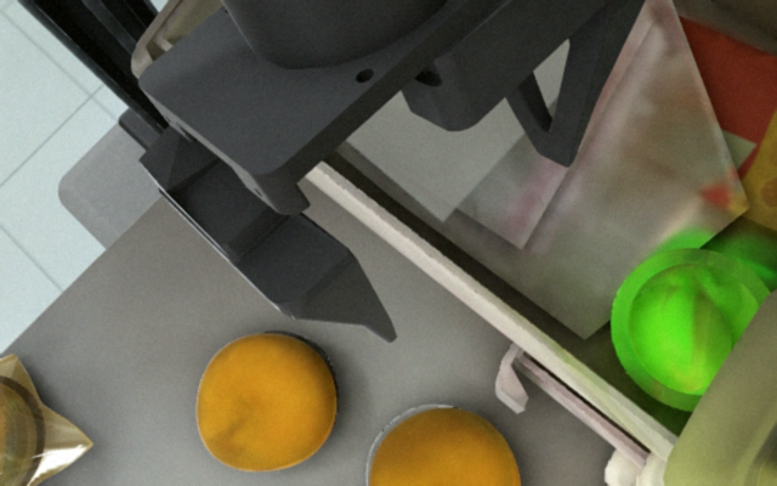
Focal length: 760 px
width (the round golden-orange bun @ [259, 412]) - 0.09 m
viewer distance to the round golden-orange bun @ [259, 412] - 0.46 m
